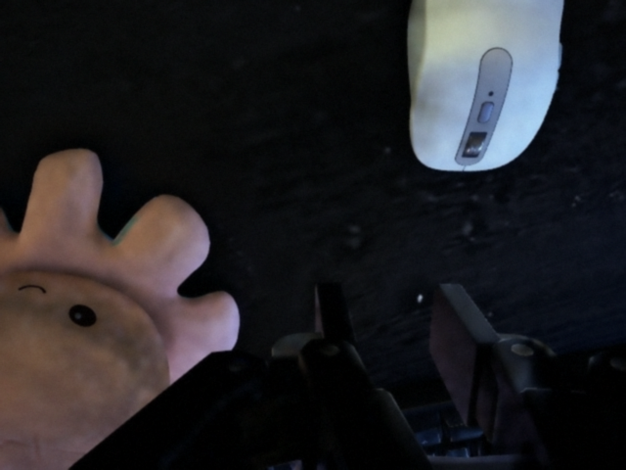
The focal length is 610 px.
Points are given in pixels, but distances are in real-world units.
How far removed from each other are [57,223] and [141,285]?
0.05 m

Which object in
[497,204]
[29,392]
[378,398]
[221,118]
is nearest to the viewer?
[378,398]

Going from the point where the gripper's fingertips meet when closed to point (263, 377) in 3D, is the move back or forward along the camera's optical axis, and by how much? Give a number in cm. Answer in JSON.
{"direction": "back", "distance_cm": 5.7}

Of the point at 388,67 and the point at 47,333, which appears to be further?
the point at 388,67

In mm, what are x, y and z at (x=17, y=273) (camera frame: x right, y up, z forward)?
(-133, -17, 274)

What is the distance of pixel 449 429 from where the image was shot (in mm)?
349

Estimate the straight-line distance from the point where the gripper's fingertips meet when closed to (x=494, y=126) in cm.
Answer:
12.7

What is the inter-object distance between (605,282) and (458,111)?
0.511ft

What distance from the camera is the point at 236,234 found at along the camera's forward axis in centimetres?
31.7

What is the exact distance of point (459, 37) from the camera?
240mm

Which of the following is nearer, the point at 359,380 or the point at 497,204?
the point at 359,380

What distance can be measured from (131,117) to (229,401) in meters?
0.21

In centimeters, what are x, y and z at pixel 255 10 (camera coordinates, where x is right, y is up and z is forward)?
(-2.5, 9.6, 26.1)

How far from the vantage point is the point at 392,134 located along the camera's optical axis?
11.49 inches

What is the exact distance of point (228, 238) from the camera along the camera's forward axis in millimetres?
318

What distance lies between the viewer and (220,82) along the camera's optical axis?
0.906 feet

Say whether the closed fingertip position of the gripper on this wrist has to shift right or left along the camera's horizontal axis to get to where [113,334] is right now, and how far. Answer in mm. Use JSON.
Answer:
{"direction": "left", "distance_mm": 104}

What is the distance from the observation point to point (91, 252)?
28.0 cm

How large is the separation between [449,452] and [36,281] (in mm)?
246

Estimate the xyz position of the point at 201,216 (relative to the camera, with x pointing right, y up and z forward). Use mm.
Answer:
(-57, 9, 311)

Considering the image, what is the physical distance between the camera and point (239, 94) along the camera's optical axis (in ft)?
0.92

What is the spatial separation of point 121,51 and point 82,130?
44mm

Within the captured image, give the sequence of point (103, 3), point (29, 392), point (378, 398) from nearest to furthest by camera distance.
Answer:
point (378, 398), point (29, 392), point (103, 3)

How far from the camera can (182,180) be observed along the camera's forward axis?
300 millimetres

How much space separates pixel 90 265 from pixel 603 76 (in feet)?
0.83

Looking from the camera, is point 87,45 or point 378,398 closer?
point 378,398

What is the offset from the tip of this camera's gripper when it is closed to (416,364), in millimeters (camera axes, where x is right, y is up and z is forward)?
(42, -56, 196)
